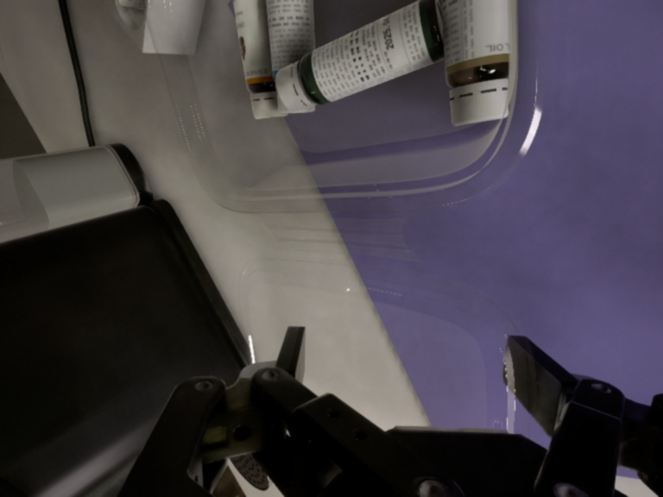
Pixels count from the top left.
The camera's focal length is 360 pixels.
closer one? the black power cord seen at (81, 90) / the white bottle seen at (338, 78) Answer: the white bottle
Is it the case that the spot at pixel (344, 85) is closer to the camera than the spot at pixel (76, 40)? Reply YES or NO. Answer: YES
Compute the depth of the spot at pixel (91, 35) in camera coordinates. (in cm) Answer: about 36.1 centimetres
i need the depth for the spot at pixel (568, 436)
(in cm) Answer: about 8.1 centimetres
